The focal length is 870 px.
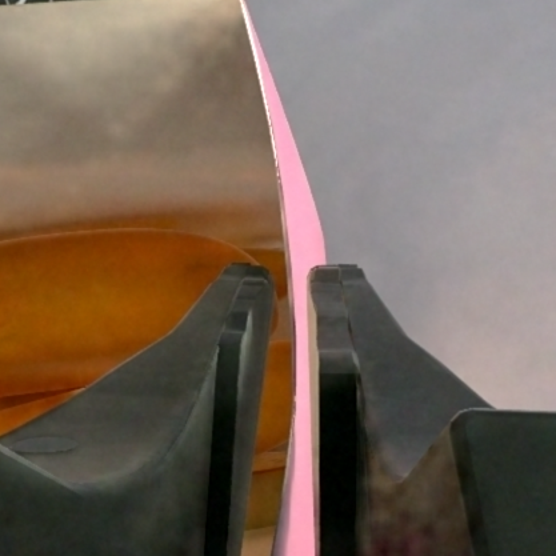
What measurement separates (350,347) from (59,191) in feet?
0.411

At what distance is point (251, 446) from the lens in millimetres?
126

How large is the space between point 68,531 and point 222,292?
0.081 metres

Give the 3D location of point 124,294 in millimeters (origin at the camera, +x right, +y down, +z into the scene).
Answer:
(-42, 4, 241)

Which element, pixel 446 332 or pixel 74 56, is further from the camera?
pixel 446 332

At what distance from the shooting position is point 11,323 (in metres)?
0.243

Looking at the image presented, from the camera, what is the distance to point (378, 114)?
1.598 feet

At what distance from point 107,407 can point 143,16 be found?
62mm

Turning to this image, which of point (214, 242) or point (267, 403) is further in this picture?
point (267, 403)

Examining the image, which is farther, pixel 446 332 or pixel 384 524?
pixel 446 332

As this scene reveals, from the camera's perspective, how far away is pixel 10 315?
24.4cm

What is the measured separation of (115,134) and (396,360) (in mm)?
92

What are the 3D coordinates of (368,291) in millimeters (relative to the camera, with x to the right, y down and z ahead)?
(13, 2, 126)

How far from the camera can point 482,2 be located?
472 millimetres

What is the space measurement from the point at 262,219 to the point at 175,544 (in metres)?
0.214

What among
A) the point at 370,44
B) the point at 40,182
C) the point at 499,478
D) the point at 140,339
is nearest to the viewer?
the point at 499,478

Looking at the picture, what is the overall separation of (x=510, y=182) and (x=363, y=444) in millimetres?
354

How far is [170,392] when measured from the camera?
3.50 inches

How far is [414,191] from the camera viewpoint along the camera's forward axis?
0.452 m

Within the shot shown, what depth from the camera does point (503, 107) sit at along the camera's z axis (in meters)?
0.436

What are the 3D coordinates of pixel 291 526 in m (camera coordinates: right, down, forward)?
(0.002, 0.043, 0.152)

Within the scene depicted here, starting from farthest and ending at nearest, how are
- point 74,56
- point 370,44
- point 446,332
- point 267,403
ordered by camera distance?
point 370,44 → point 446,332 → point 267,403 → point 74,56

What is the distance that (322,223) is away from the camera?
48.2 centimetres
